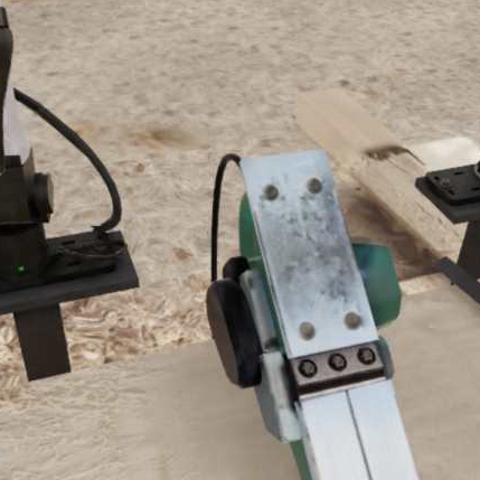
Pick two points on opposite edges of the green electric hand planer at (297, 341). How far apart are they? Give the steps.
Actual size ≈ 15.1 cm
Edge pixels: (221, 362), (398, 315)
Size in the image = sqrt((398 - 221)^2 + (362 - 315)^2) = 183 px
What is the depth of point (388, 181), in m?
2.086
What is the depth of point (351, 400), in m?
0.522
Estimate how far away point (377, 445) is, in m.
0.516
